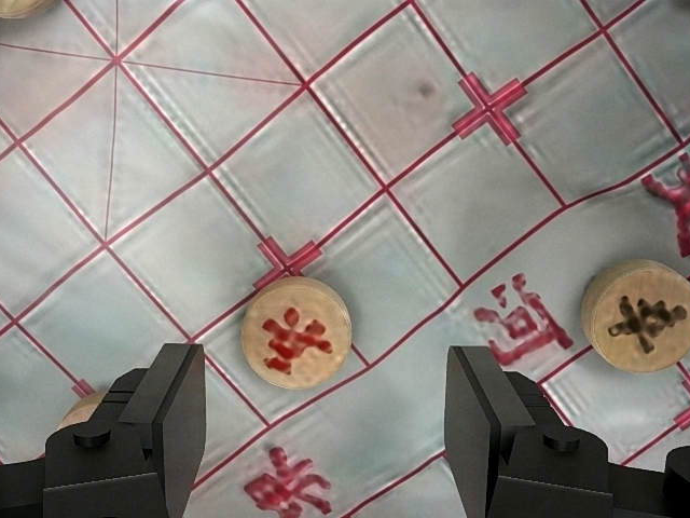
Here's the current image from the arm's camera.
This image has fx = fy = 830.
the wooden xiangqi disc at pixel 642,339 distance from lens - 7.3 inches
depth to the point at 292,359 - 7.3 inches
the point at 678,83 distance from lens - 7.1 inches
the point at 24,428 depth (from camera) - 7.8 inches
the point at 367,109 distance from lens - 7.1 inches
